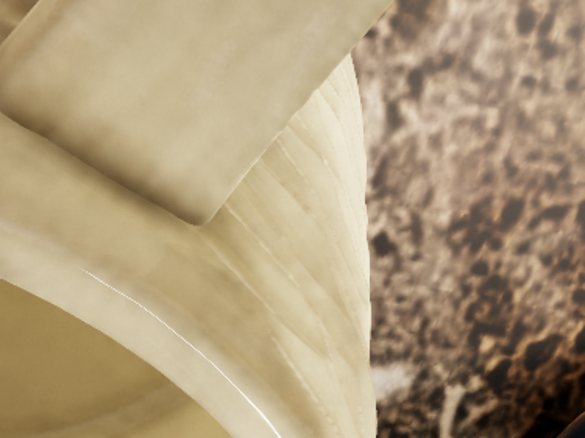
Is pixel 77,412 further back in the scene than pixel 214,222?
1. Yes
2. No
1
Is pixel 284,189 further back in the scene than pixel 378,72?
1. Yes
2. No
2
Give me the depth of pixel 0,290.
1. 27 cm
2. 16 cm
3. 9 cm
2
